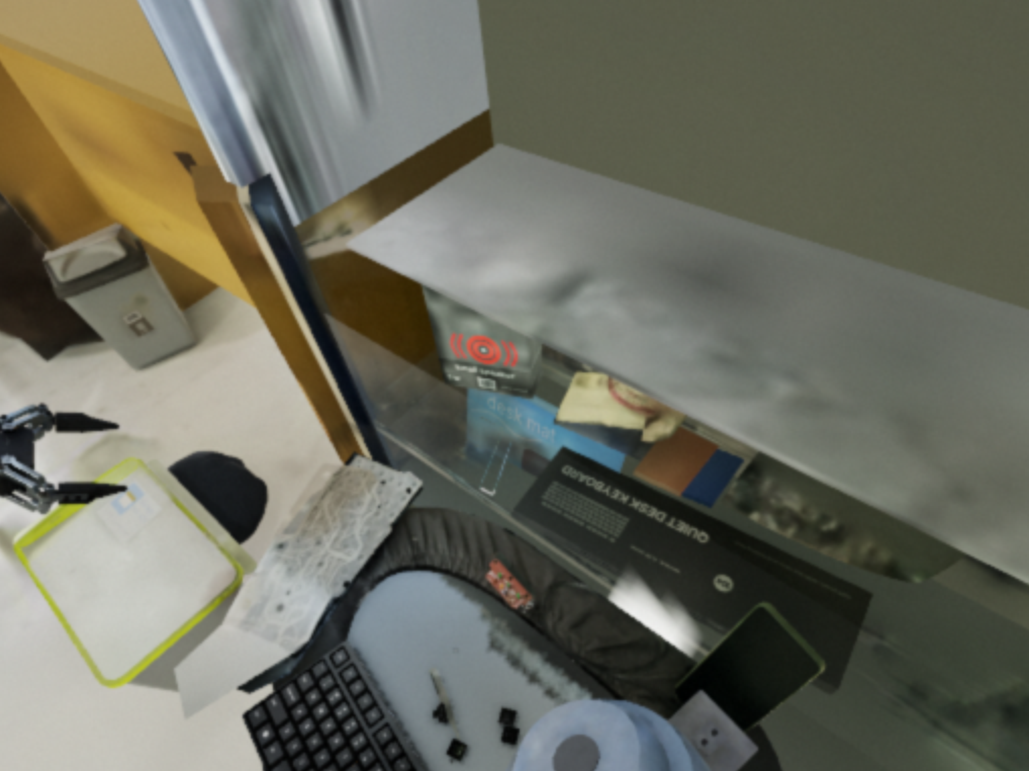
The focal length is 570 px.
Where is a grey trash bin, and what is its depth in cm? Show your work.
Position in the image: (98, 284)
Edges: (81, 239), (153, 363)
Size in the image = √((153 - 81)² + (363 - 239)²) = 143 px
Actual size ≈ 38.3 cm
Distance = focal length × actual size / size in the image = 570 × 38.3 / 143 = 152.7 cm
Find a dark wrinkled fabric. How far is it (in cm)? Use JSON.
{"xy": [459, 553], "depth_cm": 73.2}
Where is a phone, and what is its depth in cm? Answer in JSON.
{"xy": [749, 664], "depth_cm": 53.0}
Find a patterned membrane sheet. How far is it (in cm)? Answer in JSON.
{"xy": [294, 577], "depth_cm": 71.7}
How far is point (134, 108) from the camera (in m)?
0.946
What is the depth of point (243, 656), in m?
0.662
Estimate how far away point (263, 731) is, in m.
0.613
